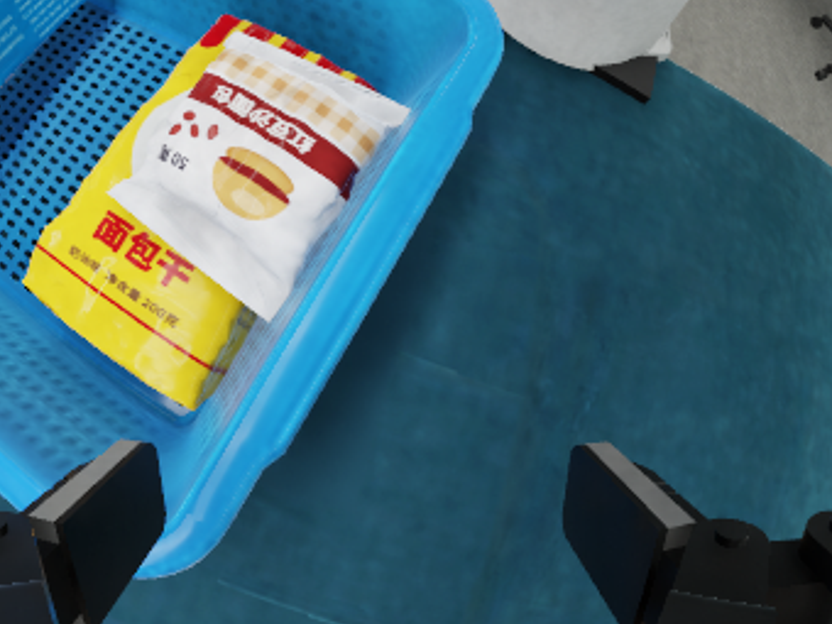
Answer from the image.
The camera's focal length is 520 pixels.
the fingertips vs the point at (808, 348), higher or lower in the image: lower
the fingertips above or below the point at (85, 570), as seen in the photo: above
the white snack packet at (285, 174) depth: 0.184 metres
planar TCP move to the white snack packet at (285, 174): left: 0.030 metres, then up: 0.073 metres
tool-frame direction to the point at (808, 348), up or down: down
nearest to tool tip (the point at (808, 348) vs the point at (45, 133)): the point at (45, 133)
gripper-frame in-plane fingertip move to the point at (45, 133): left: 0.198 metres, then up: 0.115 metres
